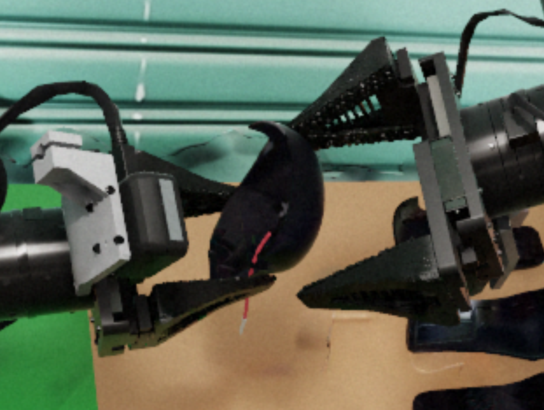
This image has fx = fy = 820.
- How far back from point (448, 282) is point (25, 235) along the optical axis, in mm? Format: JSON
- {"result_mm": 83}
- How far back from point (303, 174) is point (284, 198) along the optical axis, in mm? Format: JSON
- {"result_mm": 64}
- How far back from point (434, 205) is the wired black housing at (268, 235) along the optical axis, in mm? Format: JSON
- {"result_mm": 106}
